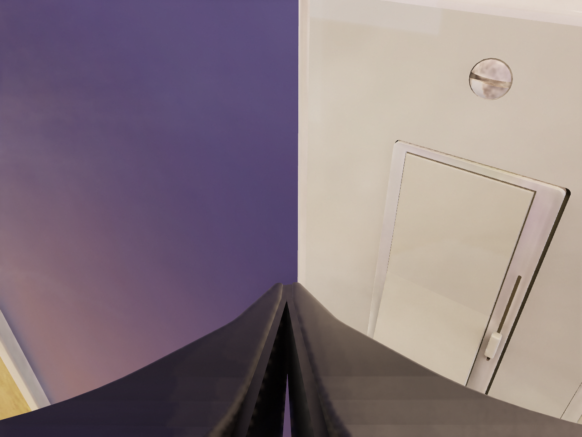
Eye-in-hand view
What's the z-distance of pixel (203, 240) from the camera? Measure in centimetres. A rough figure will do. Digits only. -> 17
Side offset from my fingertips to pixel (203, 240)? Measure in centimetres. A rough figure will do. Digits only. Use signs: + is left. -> +3
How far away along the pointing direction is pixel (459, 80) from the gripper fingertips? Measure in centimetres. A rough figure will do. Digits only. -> 1
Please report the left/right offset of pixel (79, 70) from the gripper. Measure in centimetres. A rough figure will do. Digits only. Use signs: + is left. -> +7
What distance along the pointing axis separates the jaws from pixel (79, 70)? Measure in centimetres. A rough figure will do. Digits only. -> 9
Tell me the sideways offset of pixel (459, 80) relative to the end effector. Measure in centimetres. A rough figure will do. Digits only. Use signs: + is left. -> -3
